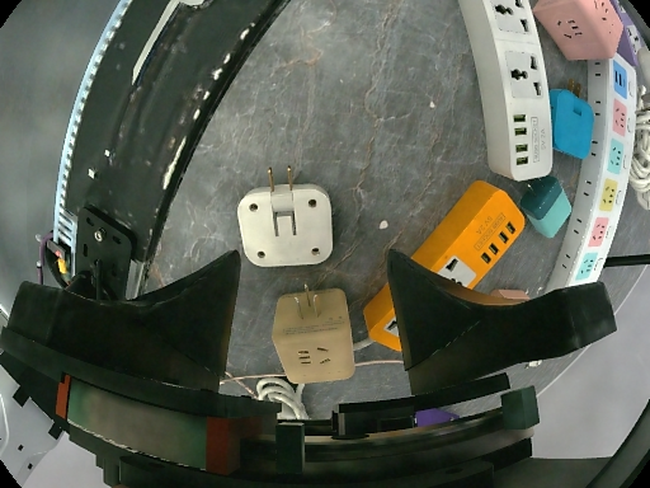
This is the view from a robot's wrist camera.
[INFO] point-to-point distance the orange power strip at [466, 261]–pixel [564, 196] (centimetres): 11.8
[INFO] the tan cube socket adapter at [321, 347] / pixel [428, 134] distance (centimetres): 17.1
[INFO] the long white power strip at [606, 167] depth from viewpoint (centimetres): 15.0
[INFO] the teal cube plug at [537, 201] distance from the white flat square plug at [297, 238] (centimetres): 20.2
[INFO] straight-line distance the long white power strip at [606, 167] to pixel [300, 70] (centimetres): 29.4
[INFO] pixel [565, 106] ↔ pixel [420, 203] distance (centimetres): 16.8
